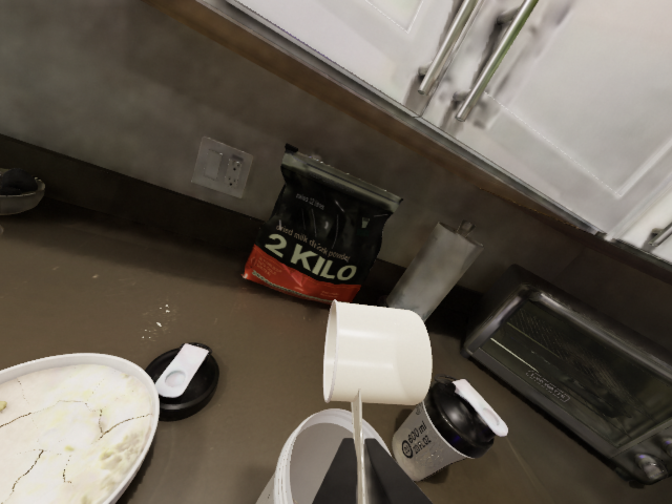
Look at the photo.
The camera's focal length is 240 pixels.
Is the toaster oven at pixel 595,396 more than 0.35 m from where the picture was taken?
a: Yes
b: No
a
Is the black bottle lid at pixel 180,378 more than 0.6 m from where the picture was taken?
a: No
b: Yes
a
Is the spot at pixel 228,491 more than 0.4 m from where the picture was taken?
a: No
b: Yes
a
